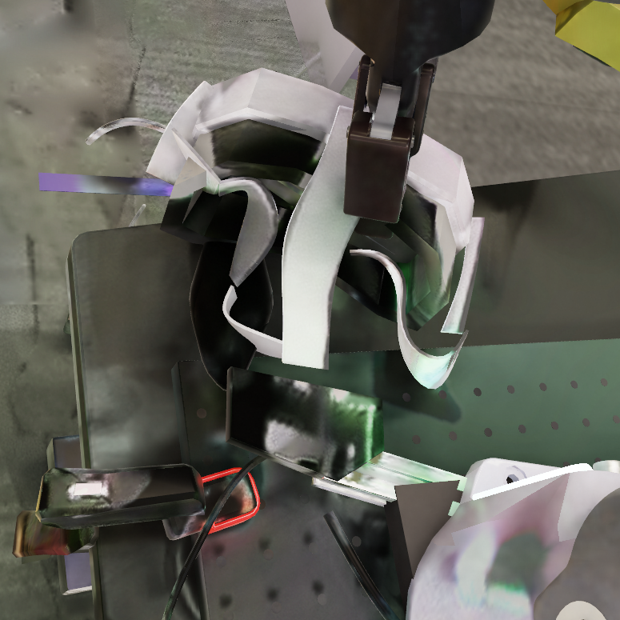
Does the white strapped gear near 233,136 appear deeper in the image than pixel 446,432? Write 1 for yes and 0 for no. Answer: 0
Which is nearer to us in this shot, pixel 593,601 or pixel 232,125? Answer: pixel 593,601
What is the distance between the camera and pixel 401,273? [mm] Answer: 442
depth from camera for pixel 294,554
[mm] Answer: 417
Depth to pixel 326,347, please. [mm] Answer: 388
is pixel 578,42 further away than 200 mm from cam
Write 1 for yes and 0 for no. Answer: 1
